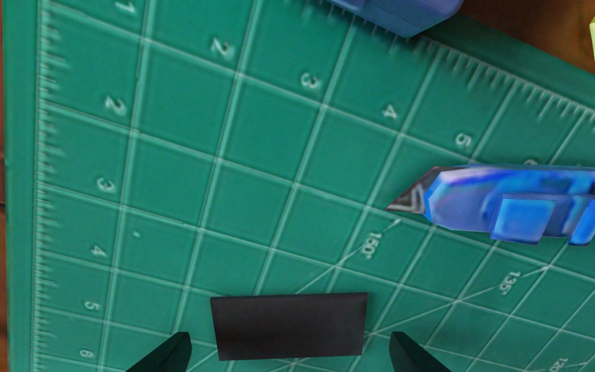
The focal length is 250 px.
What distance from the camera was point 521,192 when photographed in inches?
2.92

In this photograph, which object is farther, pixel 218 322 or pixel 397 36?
pixel 218 322

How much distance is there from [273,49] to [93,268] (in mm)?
96

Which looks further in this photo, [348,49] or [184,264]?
[184,264]

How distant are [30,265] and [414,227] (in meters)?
0.135

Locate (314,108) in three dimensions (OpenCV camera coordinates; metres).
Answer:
(0.005, -0.023, 0.074)

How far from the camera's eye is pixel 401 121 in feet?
0.250

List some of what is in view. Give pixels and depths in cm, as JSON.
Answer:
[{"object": "blue utility knife", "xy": [469, 196], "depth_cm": 7.3}]

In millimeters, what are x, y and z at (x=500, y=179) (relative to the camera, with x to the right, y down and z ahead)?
(57, -2, 71)

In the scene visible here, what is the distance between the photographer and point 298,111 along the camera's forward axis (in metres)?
0.074

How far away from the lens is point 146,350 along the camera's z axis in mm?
103

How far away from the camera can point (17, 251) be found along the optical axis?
8.6cm

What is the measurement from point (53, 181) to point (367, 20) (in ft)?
0.343

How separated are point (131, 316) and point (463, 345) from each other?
0.137m

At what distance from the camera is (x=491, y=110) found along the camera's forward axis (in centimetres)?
7.6

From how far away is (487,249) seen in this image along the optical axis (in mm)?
92

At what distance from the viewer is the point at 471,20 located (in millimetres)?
68

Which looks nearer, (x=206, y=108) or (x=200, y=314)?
(x=206, y=108)
